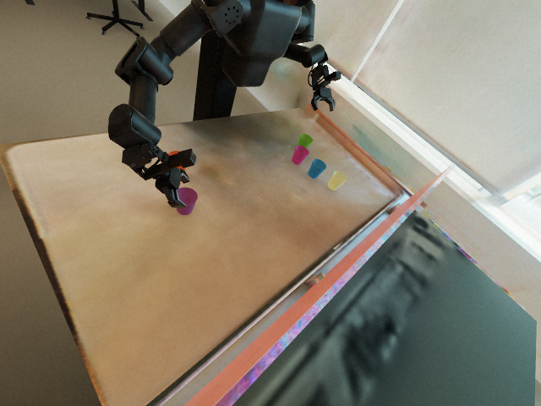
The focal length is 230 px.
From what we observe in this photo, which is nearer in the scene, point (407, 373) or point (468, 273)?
point (407, 373)

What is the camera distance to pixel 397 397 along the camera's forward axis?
711 mm

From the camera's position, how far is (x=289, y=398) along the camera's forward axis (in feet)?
2.019

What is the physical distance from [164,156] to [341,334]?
2.615 ft

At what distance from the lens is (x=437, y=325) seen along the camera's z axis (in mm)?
926

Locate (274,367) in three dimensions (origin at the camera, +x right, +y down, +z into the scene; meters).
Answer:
(0.011, 0.463, 0.647)

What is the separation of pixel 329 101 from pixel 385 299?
3.289ft

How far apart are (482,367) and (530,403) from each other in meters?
0.198

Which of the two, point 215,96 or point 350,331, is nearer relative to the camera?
point 350,331

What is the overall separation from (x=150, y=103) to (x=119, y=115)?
0.386 ft

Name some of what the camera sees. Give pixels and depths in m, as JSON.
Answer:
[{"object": "pink plastic cup", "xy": [297, 155], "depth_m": 1.225}, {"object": "blue plastic cup", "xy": [312, 172], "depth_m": 1.225}, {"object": "yellow plastic cup", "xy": [341, 178], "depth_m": 1.250}]

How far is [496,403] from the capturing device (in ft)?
2.653

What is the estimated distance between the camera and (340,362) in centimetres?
71.4

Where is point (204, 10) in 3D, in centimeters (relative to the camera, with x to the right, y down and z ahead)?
(-20.1, -59.1, 70.6)

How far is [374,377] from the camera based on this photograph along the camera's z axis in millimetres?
722

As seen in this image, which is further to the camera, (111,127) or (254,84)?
(254,84)

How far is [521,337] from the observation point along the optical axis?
1042mm

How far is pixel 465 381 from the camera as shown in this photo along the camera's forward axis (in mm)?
820
